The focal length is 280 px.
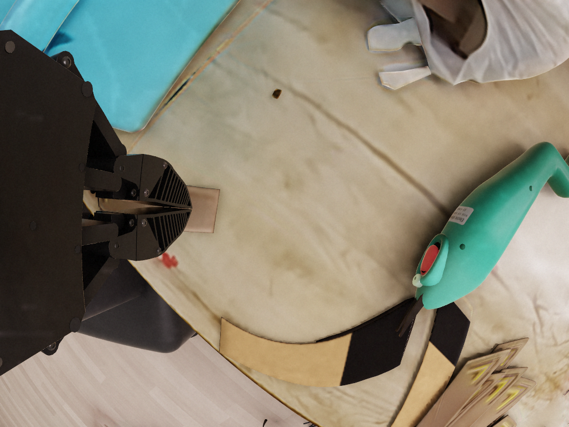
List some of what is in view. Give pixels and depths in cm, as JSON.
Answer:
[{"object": "green electric cutter", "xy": [473, 223], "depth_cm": 16.2}, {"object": "strap", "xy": [317, 361], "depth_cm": 21.0}]

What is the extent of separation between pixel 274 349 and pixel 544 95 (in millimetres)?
363

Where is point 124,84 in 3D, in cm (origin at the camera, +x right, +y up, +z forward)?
(-11.6, 9.3, 16.8)

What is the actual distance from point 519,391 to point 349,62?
0.368 meters

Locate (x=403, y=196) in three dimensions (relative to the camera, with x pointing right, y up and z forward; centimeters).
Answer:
(9.2, 1.3, 20.6)

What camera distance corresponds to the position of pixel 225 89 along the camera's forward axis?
0.223 m

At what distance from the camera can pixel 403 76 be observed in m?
0.200

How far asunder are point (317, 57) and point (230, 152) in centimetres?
10.9

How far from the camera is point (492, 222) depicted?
15.7 cm

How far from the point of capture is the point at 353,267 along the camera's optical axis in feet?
0.690

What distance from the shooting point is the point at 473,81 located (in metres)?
0.181

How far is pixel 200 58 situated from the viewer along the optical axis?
0.227 m

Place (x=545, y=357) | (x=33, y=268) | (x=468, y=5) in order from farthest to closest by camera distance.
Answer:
(x=545, y=357) → (x=468, y=5) → (x=33, y=268)

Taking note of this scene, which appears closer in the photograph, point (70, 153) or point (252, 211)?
point (70, 153)

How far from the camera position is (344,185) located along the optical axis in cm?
21.2

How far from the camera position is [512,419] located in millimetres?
180

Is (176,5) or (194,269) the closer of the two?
(176,5)

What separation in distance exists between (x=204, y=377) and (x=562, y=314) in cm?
90.6
